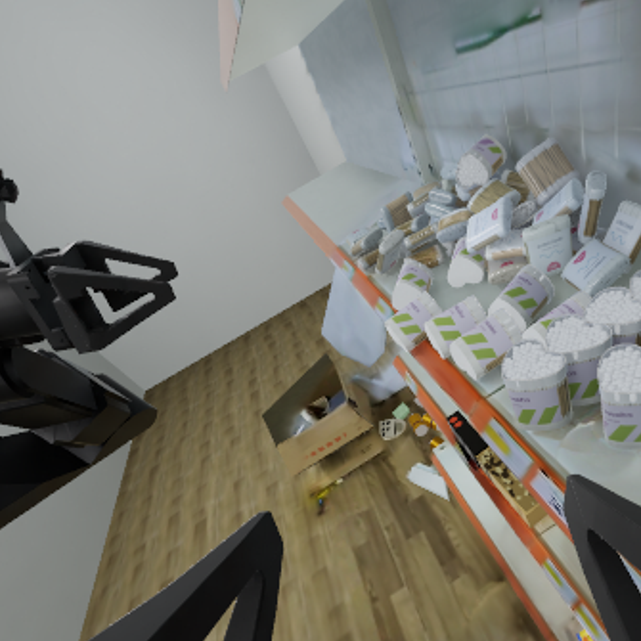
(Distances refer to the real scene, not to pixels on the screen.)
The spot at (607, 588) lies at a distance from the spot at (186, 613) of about 9 cm.
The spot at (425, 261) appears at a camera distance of 74 cm.
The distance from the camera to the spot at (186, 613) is 7 cm.
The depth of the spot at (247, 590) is 9 cm.
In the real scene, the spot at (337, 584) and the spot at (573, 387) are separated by 141 cm, point to point.
